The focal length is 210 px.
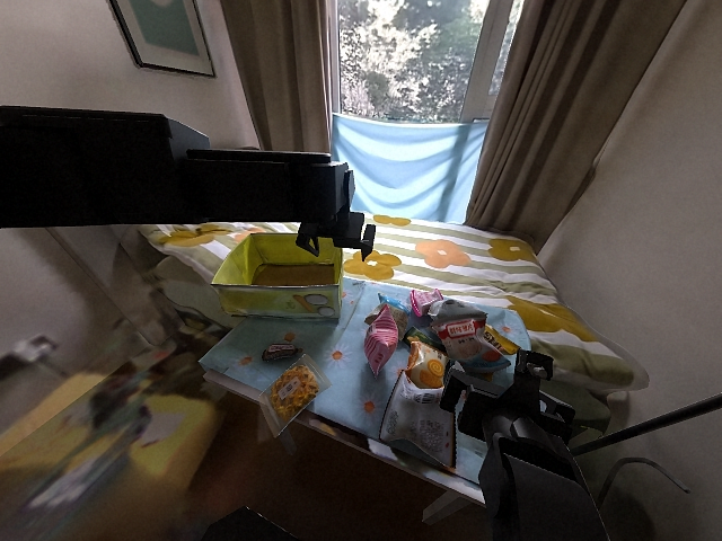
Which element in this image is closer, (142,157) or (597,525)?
(597,525)

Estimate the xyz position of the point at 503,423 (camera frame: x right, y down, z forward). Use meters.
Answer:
(0.159, 0.170, 0.239)

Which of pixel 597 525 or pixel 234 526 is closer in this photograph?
pixel 597 525

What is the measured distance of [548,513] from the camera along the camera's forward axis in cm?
16.5

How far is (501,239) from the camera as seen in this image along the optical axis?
1.332m

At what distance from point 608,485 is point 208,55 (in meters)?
2.637

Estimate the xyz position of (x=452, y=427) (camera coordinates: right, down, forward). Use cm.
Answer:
(15.4, 26.3, 35.9)

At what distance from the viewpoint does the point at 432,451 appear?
1.090 ft

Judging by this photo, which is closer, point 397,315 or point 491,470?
point 491,470

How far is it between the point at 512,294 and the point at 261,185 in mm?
1065

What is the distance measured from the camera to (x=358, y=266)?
1119mm

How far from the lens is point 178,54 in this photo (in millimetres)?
1153

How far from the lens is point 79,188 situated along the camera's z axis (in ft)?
0.705

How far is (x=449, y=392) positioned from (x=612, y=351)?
704mm

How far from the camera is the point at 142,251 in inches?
41.07

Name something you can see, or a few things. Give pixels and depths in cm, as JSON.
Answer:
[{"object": "pink striped snack bag", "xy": [373, 348], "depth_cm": 43.5}, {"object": "yellow-green box", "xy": [265, 284], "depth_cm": 68.2}]

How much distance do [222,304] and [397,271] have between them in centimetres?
77.0

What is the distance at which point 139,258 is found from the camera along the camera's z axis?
42.36 inches
